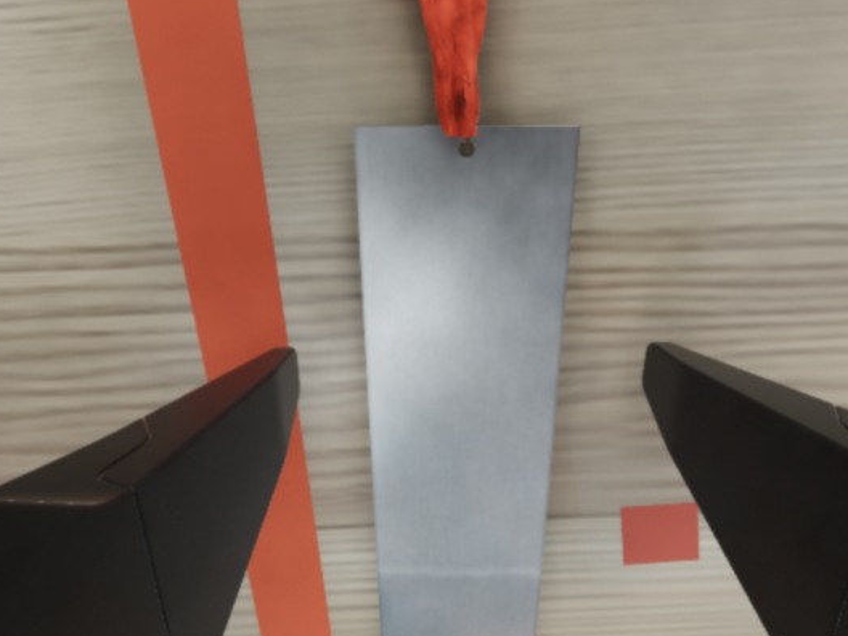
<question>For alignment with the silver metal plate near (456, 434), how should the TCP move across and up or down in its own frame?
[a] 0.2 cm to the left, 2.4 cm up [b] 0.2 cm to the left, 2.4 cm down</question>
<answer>[b]</answer>
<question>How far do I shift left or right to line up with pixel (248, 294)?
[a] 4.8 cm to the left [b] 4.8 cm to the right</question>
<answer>[a]</answer>
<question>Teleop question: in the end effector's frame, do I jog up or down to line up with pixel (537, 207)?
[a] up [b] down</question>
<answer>[a]</answer>
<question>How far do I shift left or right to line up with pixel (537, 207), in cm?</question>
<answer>1.3 cm to the right</answer>
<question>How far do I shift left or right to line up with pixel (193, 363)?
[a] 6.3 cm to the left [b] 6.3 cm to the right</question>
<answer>[a]</answer>
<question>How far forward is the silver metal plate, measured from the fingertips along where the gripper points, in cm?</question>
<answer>1.1 cm</answer>
